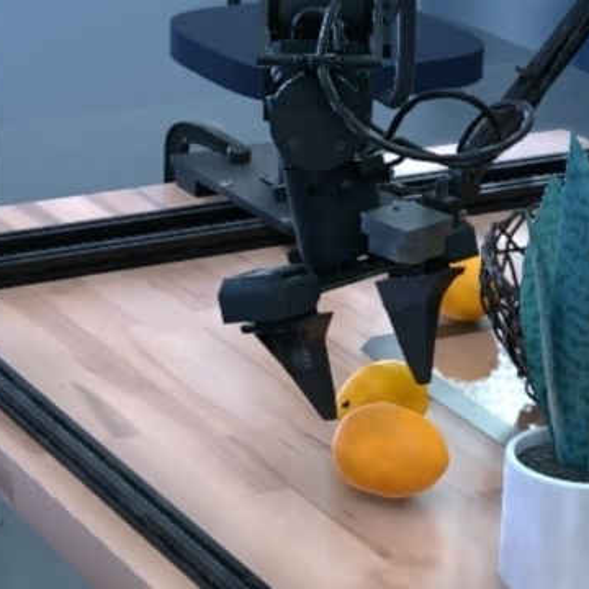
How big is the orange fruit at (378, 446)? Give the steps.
True size ~ 7.5 cm
Edges: (335, 432), (446, 469)
Apparent size = sqrt((446 - 335)**2 + (469 - 432)**2) = 117 px
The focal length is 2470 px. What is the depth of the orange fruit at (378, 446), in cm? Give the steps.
Depth = focal length * true size / apparent size = 2470 * 7.5 / 117 = 158.3 cm
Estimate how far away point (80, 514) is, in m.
1.531
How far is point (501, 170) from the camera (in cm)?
217.5
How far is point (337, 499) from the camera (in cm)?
155.9
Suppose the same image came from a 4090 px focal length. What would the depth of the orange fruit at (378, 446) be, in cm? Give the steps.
Depth = focal length * true size / apparent size = 4090 * 7.5 / 117 = 262.2 cm
